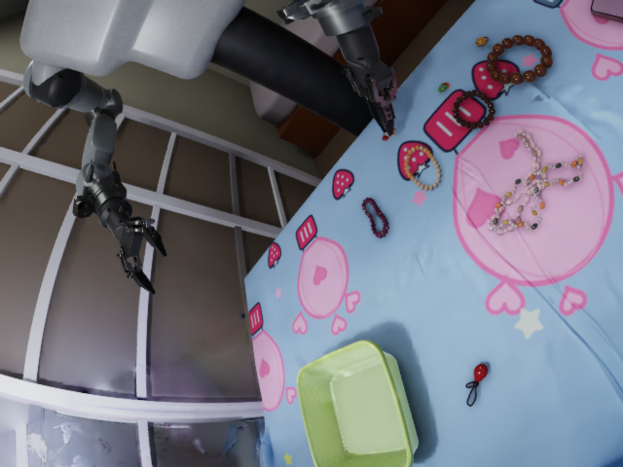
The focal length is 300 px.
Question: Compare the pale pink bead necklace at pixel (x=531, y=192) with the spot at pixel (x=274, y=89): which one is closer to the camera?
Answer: The pale pink bead necklace at pixel (x=531, y=192).

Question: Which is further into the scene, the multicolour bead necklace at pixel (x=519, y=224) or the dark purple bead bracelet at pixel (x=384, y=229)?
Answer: The dark purple bead bracelet.

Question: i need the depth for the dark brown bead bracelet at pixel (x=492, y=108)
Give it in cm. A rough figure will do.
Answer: Approximately 32 centimeters.

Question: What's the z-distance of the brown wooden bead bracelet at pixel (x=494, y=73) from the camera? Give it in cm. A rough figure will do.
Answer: Approximately 31 centimeters.

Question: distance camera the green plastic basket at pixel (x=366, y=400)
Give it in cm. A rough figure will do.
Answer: Approximately 38 centimeters.

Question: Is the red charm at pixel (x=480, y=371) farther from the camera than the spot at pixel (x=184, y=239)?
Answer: No.

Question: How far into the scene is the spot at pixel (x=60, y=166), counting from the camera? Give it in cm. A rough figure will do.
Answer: Approximately 73 centimeters.

